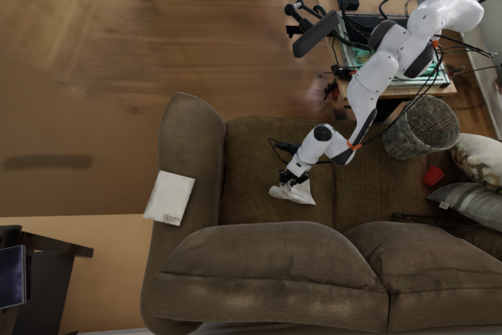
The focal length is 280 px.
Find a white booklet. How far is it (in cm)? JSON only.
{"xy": [174, 200], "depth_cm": 101.0}
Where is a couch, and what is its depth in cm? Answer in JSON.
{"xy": [261, 265], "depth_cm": 83.2}
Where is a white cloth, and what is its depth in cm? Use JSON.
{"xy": [293, 195], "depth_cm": 129.3}
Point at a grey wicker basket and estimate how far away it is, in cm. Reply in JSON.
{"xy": [407, 136], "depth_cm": 131.0}
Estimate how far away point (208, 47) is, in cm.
221.1
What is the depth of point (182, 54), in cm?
215.3
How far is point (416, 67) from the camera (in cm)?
89.3
